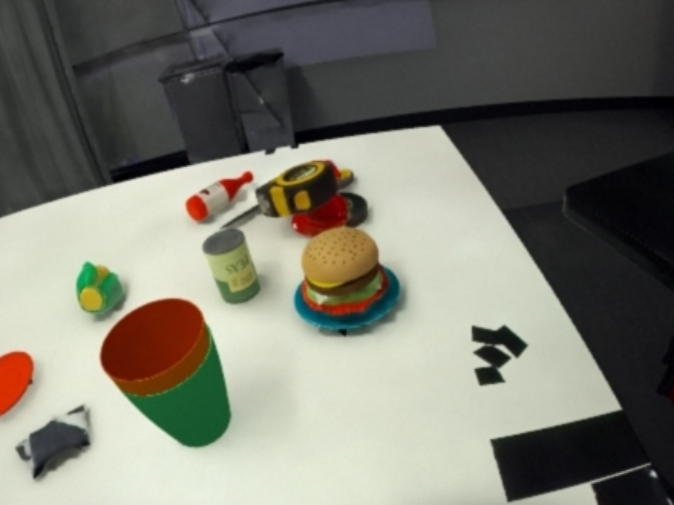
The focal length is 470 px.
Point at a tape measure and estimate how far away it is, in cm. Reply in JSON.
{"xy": [274, 201], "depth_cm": 50.9}
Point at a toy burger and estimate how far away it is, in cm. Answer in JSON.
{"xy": [328, 267], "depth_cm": 38.1}
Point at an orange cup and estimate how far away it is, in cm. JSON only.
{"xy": [161, 329], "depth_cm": 32.1}
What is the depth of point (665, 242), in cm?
36.5
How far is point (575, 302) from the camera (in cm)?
150.9
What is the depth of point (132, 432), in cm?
33.3
